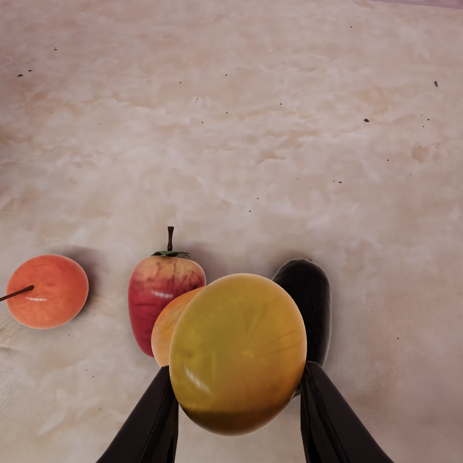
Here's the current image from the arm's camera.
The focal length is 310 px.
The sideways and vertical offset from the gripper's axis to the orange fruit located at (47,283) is 11.8 centimetres to the left and 3.6 centimetres down.
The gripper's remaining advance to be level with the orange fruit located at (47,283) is 9.4 centimetres.
